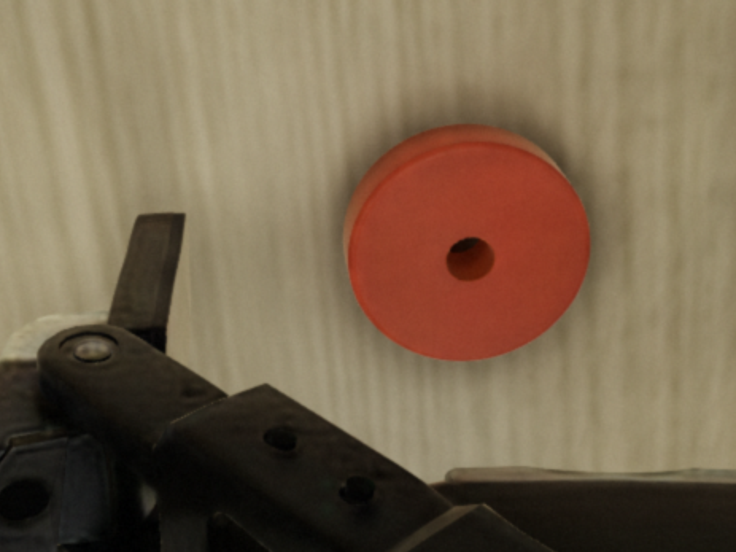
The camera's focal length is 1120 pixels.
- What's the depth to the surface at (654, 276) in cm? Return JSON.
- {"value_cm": 18.8}
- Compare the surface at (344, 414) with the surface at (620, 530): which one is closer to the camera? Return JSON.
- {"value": "surface at (620, 530)"}
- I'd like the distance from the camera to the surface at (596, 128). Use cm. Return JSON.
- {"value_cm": 17.5}
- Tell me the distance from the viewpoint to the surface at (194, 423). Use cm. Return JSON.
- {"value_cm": 9.6}
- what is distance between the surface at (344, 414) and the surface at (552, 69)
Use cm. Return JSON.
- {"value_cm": 6.7}
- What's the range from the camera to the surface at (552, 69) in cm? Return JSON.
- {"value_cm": 17.0}
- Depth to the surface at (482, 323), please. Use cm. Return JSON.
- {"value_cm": 17.6}
